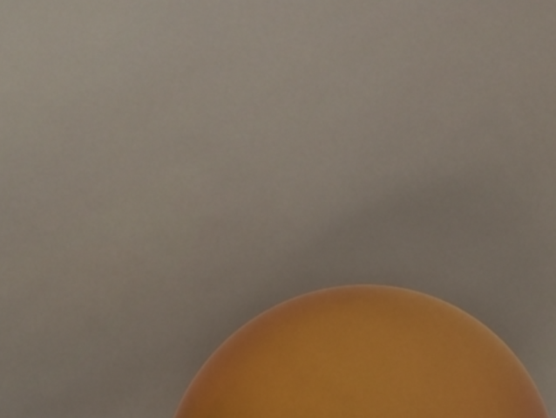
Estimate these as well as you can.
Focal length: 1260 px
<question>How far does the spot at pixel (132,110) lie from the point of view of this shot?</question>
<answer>23.3 cm from the camera.</answer>
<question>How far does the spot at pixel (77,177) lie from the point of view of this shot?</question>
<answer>23.2 cm from the camera.</answer>
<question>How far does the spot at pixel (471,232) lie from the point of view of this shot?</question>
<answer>27.0 cm from the camera.</answer>
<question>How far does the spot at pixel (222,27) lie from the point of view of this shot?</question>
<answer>23.5 cm from the camera.</answer>
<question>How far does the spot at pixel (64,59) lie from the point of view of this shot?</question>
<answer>22.5 cm from the camera.</answer>
